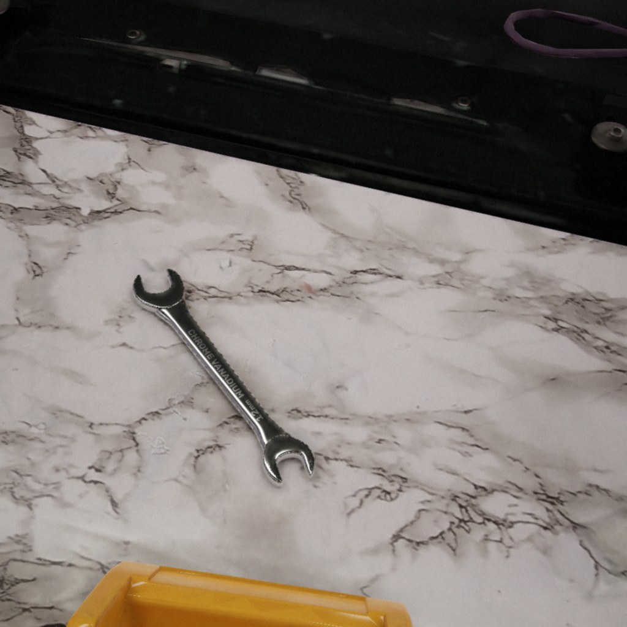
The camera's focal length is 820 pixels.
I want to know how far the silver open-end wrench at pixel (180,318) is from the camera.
roughly 44.6 centimetres
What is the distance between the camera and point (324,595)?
roughly 33.5 centimetres
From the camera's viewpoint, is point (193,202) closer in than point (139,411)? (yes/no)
no
